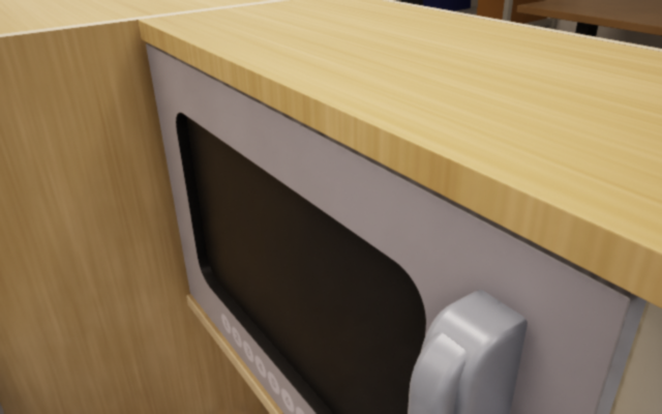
Camera-to-spot at pixel (194, 163) range?
a: 14 in
b: 4 in
c: 2 in
d: 7 in
-> a
What distance is the spot at pixel (366, 83) from the camera at?
a: 51 in
b: 15 in
c: 28 in
d: 8 in
-> d
Estimate depth: the spot at pixel (215, 307).
a: 32 in
b: 137 in
c: 66 in
d: 15 in
-> d
How far into the scene is the spot at pixel (469, 56), counting from the camera?
a: 3 in
b: 5 in
c: 10 in
-> c
